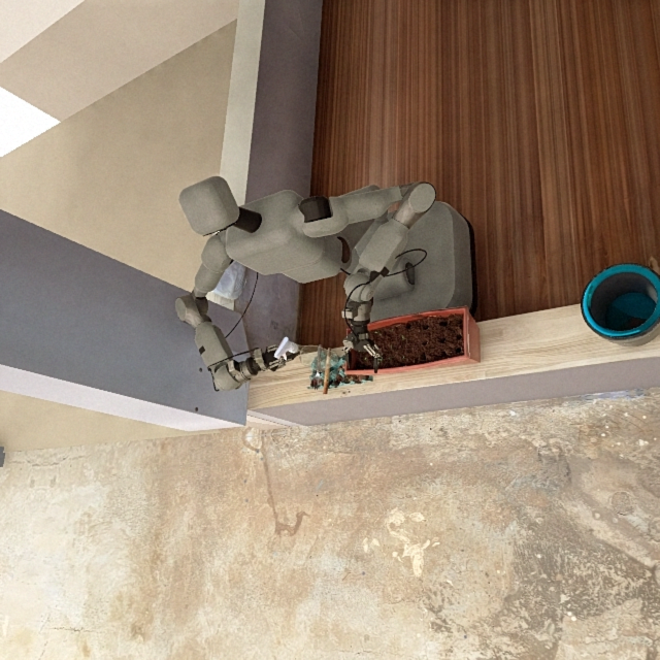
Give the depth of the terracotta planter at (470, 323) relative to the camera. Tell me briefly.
About 7.3 feet.

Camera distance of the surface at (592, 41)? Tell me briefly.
9.8 feet or so.

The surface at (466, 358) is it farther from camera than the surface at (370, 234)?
no

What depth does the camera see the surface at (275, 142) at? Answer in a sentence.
The depth is 11.9 feet.

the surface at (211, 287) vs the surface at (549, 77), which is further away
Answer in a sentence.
The surface at (549, 77) is the farther one.

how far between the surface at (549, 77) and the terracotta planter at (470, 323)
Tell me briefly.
Estimated: 5.0 feet.

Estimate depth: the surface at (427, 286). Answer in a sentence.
That's 9.2 feet.

